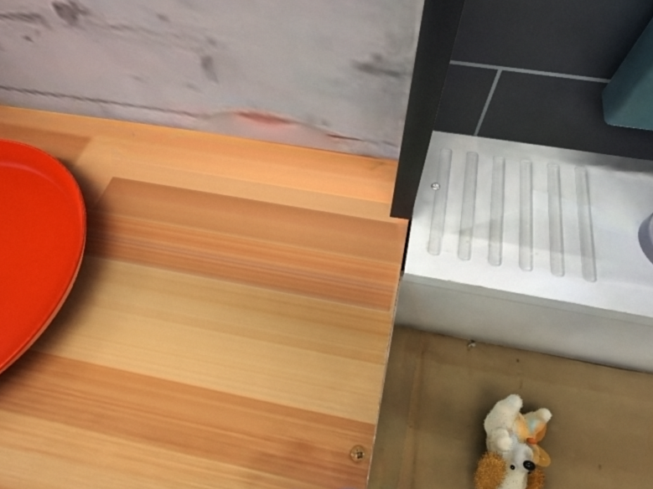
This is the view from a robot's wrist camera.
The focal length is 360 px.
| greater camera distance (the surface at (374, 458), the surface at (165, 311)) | The surface at (374, 458) |
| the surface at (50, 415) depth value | 18.3 centimeters |
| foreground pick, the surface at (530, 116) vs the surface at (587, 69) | The surface at (587, 69) |
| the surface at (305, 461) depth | 16.2 centimeters |
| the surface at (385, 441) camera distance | 24.5 centimeters |
